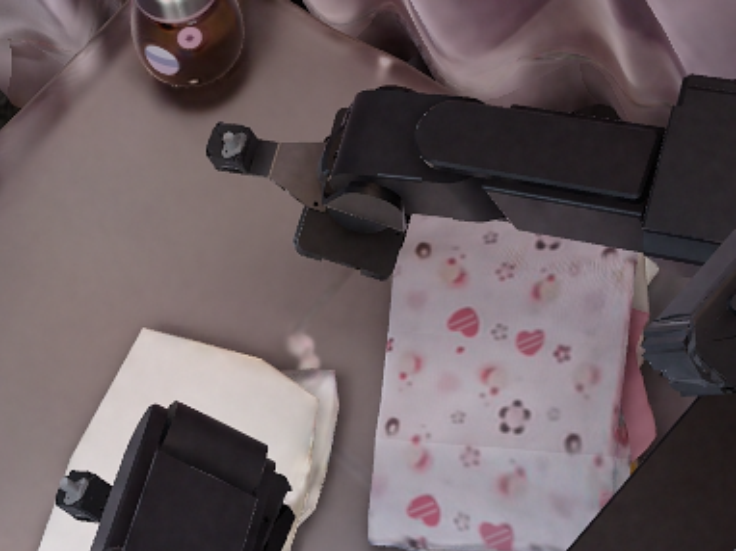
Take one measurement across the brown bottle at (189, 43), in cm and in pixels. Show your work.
Actual span ≈ 8.1 cm
Opposite edges: (134, 43), (242, 43)
Span in pixels = 242 - 134 = 108 px
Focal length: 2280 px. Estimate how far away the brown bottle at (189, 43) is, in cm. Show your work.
Distance = focal length × actual span / span in pixels = 2280 × 8.1 / 108 = 171.0 cm
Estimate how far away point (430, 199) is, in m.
1.374
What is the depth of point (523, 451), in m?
1.548
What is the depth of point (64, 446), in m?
1.630
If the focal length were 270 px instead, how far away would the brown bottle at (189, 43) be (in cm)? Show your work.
Distance = focal length × actual span / span in pixels = 270 × 8.1 / 108 = 20.2 cm
